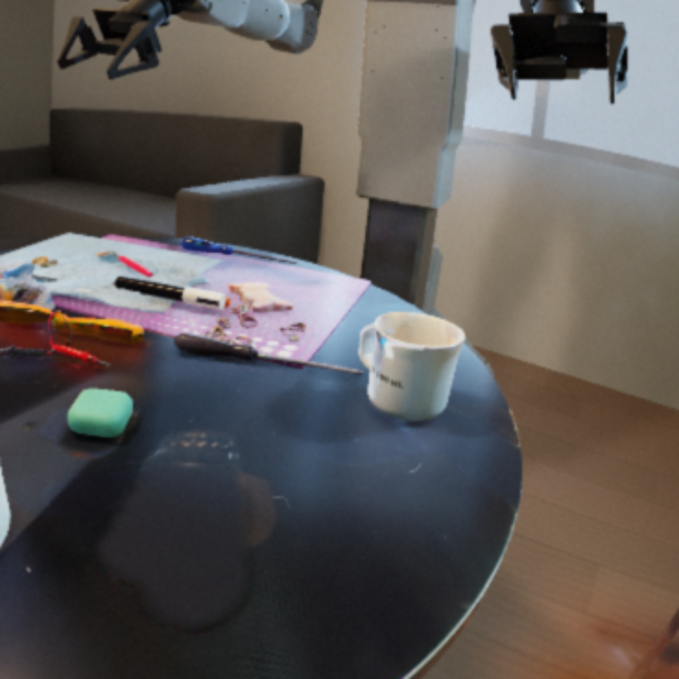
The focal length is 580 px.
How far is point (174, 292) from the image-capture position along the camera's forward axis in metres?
0.645

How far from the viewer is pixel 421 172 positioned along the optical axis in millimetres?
1059

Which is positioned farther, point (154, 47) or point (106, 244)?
point (106, 244)

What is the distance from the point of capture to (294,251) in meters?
2.592

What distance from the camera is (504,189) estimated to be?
2312 millimetres

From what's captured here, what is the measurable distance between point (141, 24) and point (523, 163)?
192.8 centimetres

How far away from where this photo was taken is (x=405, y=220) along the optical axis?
112.2cm

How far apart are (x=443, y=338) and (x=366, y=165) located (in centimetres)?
67.4

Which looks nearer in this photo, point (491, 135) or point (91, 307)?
point (91, 307)

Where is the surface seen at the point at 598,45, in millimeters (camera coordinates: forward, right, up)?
(497, 274, 286)

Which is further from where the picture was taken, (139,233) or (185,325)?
(139,233)

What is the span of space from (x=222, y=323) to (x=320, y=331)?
10.7cm

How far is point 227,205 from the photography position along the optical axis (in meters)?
2.083

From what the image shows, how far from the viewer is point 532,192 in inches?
88.93

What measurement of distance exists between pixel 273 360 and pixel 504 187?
2016mm

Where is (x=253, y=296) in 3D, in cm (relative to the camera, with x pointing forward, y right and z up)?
(67.9, -10.1, 5.1)

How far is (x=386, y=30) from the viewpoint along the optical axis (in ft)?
3.220
